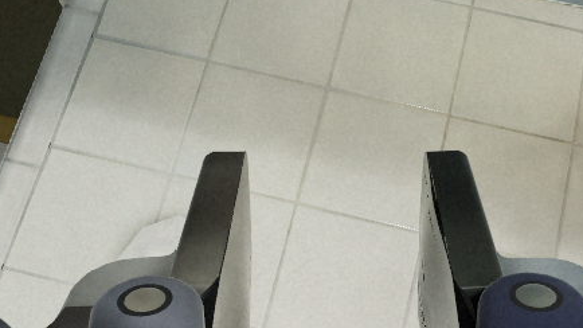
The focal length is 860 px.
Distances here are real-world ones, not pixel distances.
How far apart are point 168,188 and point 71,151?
0.304 feet

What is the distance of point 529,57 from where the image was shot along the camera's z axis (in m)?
0.771

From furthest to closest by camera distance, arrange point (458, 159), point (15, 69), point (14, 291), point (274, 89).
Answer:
point (15, 69), point (274, 89), point (14, 291), point (458, 159)

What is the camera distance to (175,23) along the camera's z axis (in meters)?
0.792

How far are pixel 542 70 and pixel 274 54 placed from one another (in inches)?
9.50

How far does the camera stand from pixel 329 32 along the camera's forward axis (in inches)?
30.88

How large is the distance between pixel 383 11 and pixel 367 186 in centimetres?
17.0

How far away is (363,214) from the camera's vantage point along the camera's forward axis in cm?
72.8

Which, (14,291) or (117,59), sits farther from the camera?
(117,59)

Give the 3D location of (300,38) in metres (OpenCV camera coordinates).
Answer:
(0.008, -0.115, 0.783)

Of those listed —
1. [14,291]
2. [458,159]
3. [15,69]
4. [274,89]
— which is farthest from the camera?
[15,69]

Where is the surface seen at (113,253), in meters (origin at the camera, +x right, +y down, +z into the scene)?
(-0.148, 0.074, 0.724)

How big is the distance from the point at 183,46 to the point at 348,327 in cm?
29.2

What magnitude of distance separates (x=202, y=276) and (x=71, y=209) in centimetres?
66.0

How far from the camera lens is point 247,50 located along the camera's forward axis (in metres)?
0.781

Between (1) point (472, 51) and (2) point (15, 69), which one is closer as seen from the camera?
(1) point (472, 51)

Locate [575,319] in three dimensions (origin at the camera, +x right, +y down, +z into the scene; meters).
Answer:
(0.029, 0.016, 0.088)

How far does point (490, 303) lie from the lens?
0.298 feet

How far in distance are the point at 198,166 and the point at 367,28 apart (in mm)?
199

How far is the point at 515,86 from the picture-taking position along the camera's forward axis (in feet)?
2.499

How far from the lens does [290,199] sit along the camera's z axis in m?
0.735

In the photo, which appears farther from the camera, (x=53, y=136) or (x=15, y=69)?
(x=15, y=69)

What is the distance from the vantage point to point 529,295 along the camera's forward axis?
3.57 inches
